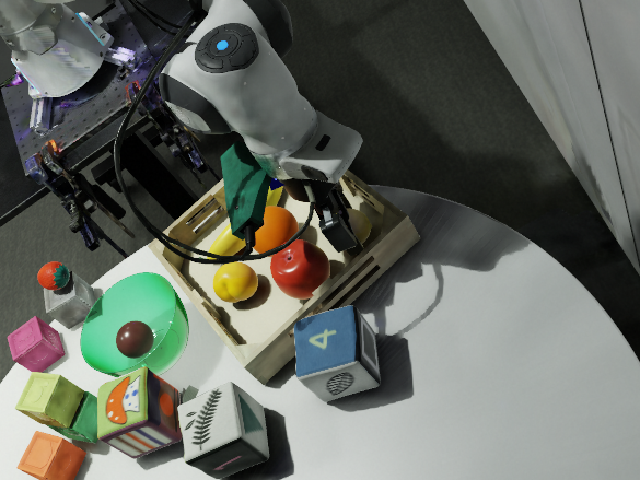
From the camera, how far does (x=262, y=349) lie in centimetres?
100.6

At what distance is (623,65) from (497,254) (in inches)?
12.31

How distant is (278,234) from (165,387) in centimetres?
25.1

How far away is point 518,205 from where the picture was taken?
1.95m

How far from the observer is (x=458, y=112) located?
7.258ft

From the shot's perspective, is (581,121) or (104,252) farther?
(104,252)

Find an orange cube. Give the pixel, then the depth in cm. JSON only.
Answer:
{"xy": [54, 469], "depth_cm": 105.7}

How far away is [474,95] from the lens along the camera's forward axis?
222.3 centimetres

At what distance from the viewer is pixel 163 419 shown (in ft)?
3.35

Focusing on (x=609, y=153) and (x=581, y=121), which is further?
(x=581, y=121)

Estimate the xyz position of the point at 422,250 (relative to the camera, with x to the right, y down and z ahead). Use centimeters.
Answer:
(13.4, 1.4, 105.6)

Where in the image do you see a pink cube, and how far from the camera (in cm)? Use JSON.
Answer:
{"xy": [39, 338], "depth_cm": 118.9}

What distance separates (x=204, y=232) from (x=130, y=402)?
0.32m

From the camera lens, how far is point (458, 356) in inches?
37.35

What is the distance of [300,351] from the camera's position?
94.8 cm

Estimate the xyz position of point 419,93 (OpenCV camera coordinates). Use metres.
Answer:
(0.286, -0.421, 2.319)

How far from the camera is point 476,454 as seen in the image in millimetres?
875

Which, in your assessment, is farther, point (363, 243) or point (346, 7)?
point (346, 7)

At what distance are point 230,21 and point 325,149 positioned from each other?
7.24 inches

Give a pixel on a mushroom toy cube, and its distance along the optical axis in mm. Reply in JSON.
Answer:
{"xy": [153, 421], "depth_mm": 1000}

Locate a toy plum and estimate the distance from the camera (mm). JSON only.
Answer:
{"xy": [139, 339], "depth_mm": 1119}
